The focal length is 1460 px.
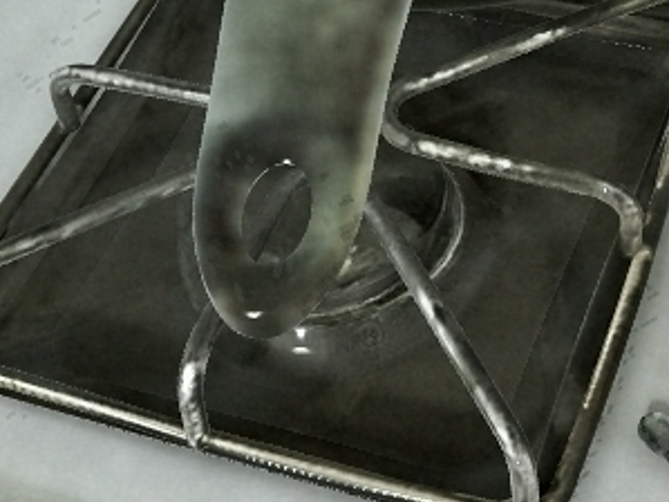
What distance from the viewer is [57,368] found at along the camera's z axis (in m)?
0.50

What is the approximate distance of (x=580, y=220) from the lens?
0.51 meters

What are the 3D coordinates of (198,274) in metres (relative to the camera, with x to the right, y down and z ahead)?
(-0.047, 0.008, 0.509)

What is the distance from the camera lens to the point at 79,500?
44.1cm

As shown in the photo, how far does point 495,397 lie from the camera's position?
1.322 feet

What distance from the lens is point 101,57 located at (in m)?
0.56

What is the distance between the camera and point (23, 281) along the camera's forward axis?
51.2 cm

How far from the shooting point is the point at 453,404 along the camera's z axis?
0.47 meters

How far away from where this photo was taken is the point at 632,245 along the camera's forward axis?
18.18 inches

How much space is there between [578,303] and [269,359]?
105mm

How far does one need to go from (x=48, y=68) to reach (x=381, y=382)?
0.621 ft

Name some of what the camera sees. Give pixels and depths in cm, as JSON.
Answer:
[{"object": "stove grate", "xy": [468, 361], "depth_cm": 41.1}]

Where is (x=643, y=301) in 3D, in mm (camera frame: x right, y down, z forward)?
(99, 16, 462)
